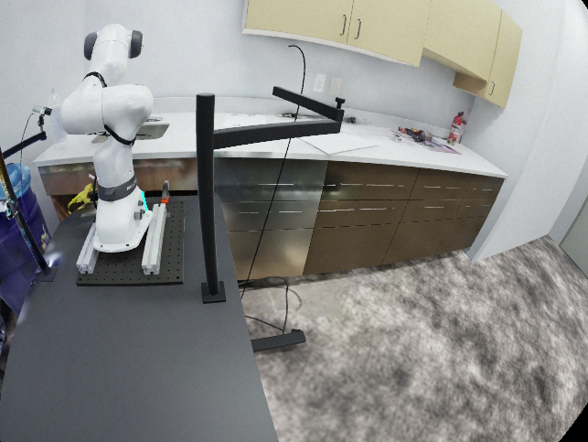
What's the distance from my viewpoint to the spot at 402,53? Tell me briefly. Answer: About 1.07 m.
farther from camera: the spot at 413,229 or the spot at 199,284? Tell me briefly. Answer: The spot at 413,229.
please estimate depth for the spot at 56,322
Tell me briefly. Answer: About 0.38 m from the camera.
Tell me: the spot at 395,202 or the spot at 406,241, which is nearer the camera? Tell me briefly. Answer: Closer: the spot at 395,202
How far back from the lens is the spot at 390,354? Tell me briefly. Answer: 1.22 m.
